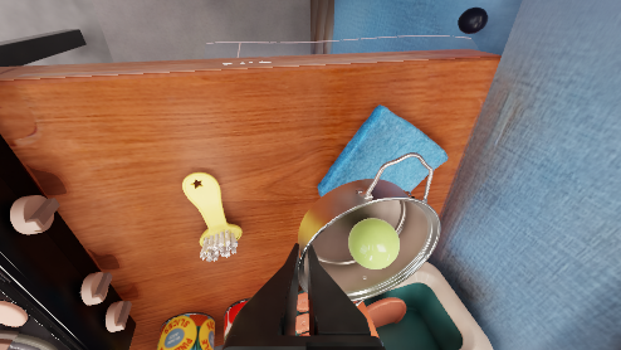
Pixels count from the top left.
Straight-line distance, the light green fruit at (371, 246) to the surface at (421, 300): 30.4 cm.
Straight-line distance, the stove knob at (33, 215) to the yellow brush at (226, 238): 13.4 cm.
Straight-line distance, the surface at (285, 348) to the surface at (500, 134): 27.7 cm.
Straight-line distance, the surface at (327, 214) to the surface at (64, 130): 19.5 cm.
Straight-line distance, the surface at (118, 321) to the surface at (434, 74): 38.4 cm.
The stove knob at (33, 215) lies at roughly 17.6 cm from the camera.
